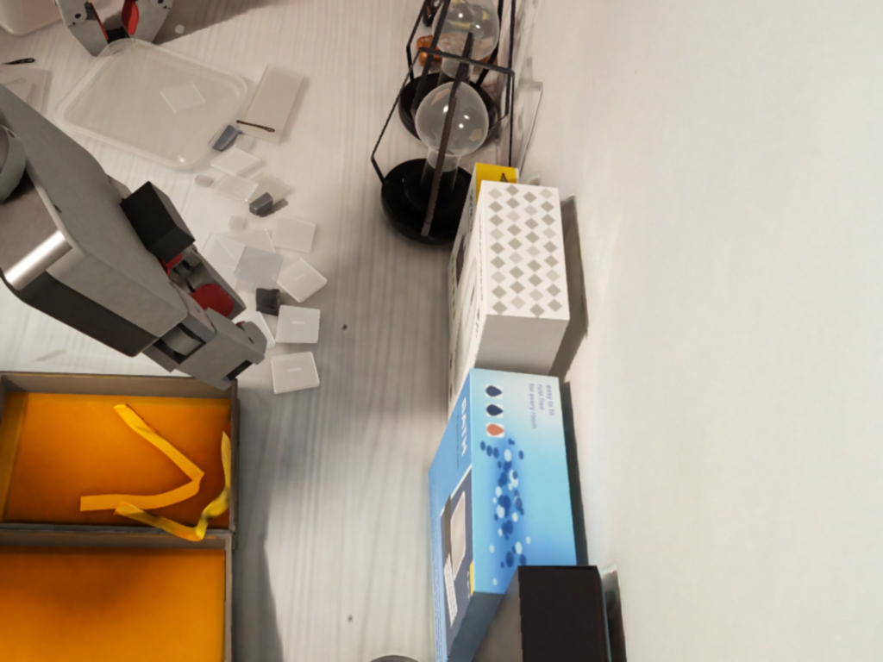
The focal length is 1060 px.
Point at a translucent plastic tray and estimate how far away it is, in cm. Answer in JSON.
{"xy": [140, 125], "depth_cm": 97.2}
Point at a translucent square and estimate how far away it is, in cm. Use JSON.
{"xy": [271, 263], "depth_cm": 88.6}
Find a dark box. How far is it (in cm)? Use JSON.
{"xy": [504, 622], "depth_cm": 58.5}
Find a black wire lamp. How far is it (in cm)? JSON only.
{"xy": [461, 122], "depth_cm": 86.4}
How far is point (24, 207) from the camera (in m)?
0.522
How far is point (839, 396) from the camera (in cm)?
36.7
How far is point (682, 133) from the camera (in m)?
0.546
